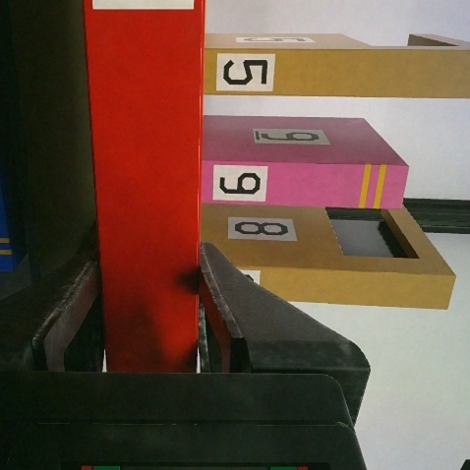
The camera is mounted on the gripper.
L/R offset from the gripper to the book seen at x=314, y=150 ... Right: 0.089 metres
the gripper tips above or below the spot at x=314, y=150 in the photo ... Below
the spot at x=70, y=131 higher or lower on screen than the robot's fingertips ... Higher
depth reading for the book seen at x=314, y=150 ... 0.313 metres
